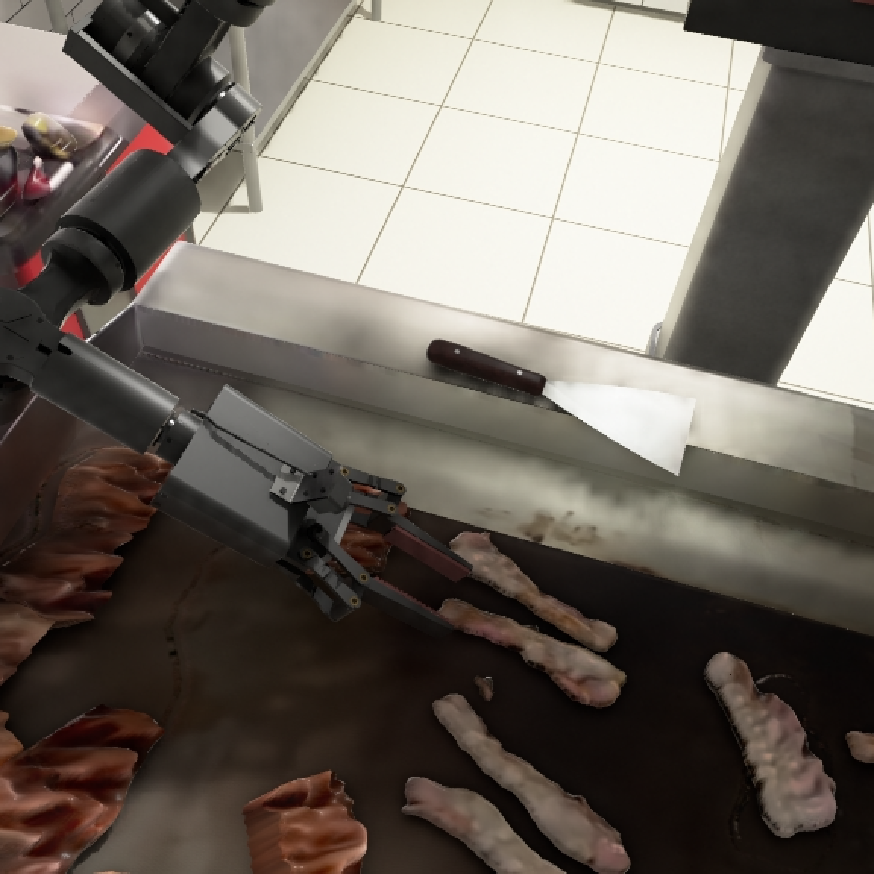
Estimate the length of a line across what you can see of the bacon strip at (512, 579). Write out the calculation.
Physical size ≈ 14.8 cm
Edges: (455, 537), (606, 650)
Size in pixels = √((606 − 455)² + (650 − 537)²) = 189 px
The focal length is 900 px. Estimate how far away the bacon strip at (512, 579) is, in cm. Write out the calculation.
Distance = focal length × physical size / size in pixels = 900 × 14.8 / 189 = 70.5 cm
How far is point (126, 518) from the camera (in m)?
0.726
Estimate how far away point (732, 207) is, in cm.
91.9
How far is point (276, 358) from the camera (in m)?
0.833
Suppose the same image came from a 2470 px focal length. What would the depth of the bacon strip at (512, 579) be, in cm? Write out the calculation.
Distance = focal length × physical size / size in pixels = 2470 × 14.8 / 189 = 193.4 cm
